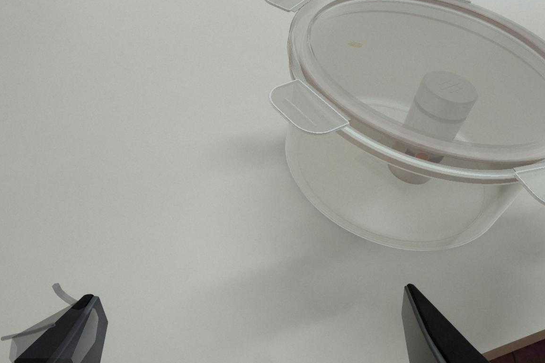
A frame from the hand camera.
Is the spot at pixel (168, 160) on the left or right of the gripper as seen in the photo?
left
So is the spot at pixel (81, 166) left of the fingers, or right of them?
left
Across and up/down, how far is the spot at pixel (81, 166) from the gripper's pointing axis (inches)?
left: 4.3 in / down: 1.9 in
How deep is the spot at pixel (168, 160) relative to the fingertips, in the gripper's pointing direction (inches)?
6.7 in
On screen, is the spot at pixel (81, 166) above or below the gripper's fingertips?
above
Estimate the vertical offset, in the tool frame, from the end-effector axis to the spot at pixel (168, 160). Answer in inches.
down: 2.0 in
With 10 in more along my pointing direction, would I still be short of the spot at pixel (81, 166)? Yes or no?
no
